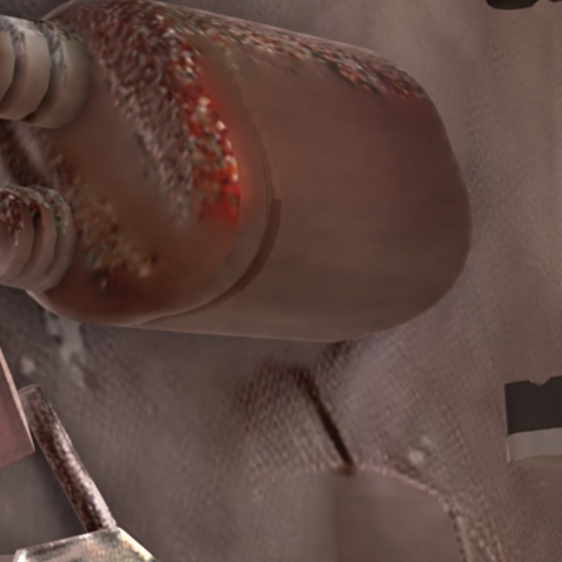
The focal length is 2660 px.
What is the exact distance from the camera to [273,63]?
1.588 ft

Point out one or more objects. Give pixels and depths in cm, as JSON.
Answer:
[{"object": "reddish-brown solenoid", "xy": [225, 155], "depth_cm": 45.9}, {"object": "thin metal rod", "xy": [71, 466], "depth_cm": 49.4}]

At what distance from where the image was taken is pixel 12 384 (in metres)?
0.460

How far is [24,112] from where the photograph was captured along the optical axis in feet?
1.532

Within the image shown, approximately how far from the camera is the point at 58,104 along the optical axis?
470 millimetres

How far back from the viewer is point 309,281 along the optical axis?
48.0cm

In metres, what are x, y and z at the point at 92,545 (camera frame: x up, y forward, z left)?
(-0.045, 0.451, 0.032)

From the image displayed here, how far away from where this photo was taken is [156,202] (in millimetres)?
462

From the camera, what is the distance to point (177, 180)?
460mm

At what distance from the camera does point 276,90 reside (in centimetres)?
47.9
